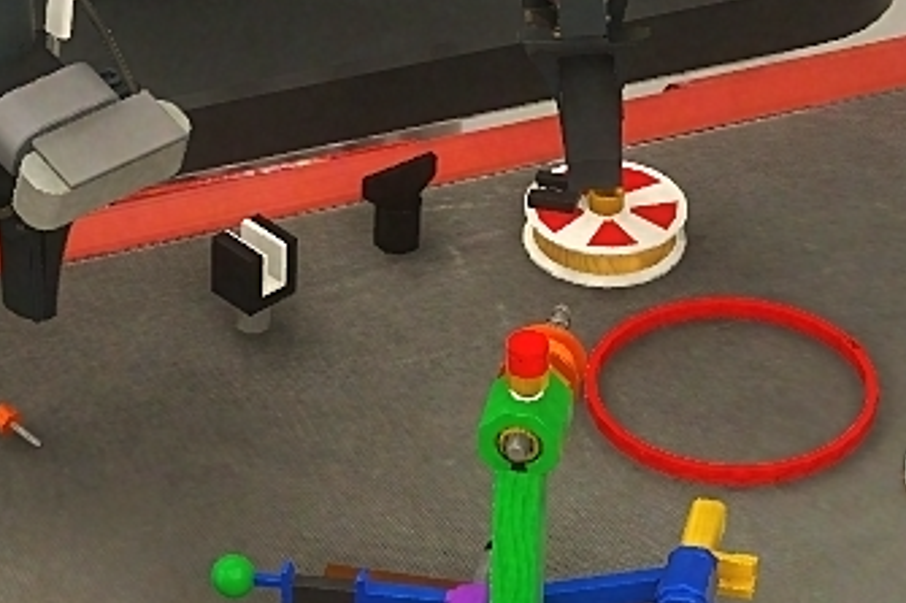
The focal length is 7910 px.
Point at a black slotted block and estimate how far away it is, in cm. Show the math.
Location: (244, 260)
Edge pixels: (254, 214), (254, 332)
Size in the image = 332 − 214 = 118 px
Real size ≈ 5.2 cm
Depth = focal length × real size / size in the image = 7910 × 5.2 / 118 = 348.6 cm
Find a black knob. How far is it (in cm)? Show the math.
Location: (398, 209)
Edge pixels: (400, 162), (400, 253)
Size in the image = 253 − 162 = 91 px
Real size ≈ 4.2 cm
Depth = focal length × real size / size in the image = 7910 × 4.2 / 91 = 365.1 cm
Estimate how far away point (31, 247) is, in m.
3.349
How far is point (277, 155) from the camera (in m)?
3.676
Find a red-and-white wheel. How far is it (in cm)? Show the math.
Location: (566, 225)
Edge pixels: (528, 224), (684, 224)
Size in the image = 684 − 528 = 156 px
Real size ≈ 6.9 cm
Depth = focal length × real size / size in the image = 7910 × 6.9 / 156 = 349.9 cm
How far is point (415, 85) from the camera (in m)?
3.682
